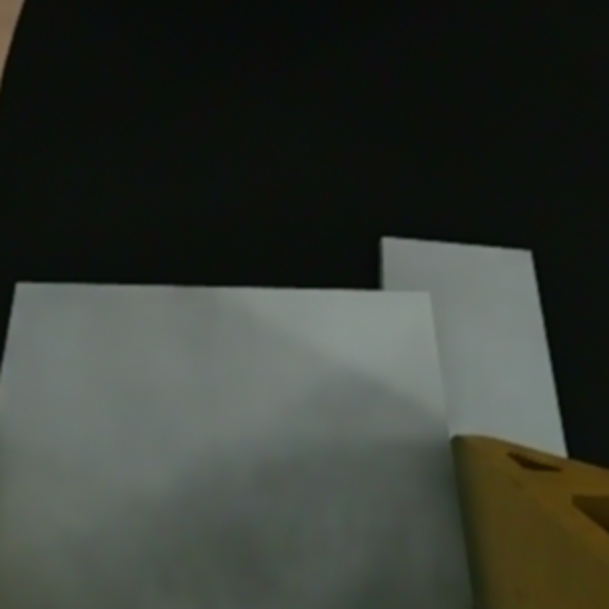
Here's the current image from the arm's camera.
Depth reading at the light blue square block at (156, 444)? Answer in a sentence.
The light blue square block at (156, 444) is at a depth of 8.9 centimeters.
What is the depth value of the spot at (10, 6)? Answer in a sentence.
In camera coordinates, the spot at (10, 6) has a depth of 20.5 centimeters.
Is the spot at (244, 20) nearer than 9 centimeters to the camera or not?
No
Roughly how far is the spot at (264, 600) from the light blue square block at (156, 444) in the actual scene? Answer in a sentence.
The 3D distance between the spot at (264, 600) and the light blue square block at (156, 444) comes to 2.8 centimeters.
Find the distance between the spot at (596, 568) and the camera. Answer in a sentence.
In camera coordinates, the spot at (596, 568) has a depth of 6.7 centimeters.
